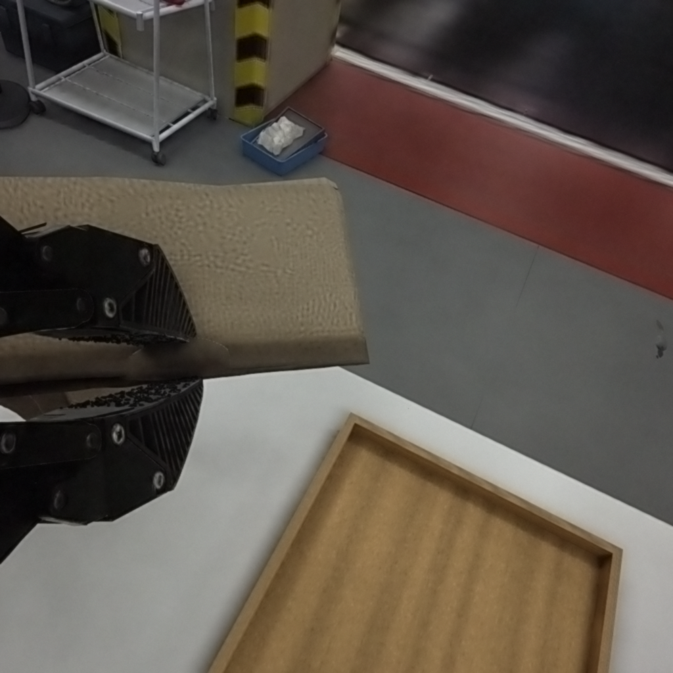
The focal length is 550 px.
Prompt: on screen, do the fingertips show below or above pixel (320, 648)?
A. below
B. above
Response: B.

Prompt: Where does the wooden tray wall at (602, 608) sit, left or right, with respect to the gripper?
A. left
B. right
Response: B.

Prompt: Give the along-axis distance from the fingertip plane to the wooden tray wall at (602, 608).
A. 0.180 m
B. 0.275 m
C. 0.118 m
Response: B.

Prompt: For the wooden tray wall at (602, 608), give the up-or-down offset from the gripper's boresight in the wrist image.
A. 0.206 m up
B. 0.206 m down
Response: B.

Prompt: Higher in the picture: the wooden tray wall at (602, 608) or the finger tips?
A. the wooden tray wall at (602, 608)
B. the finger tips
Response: B.

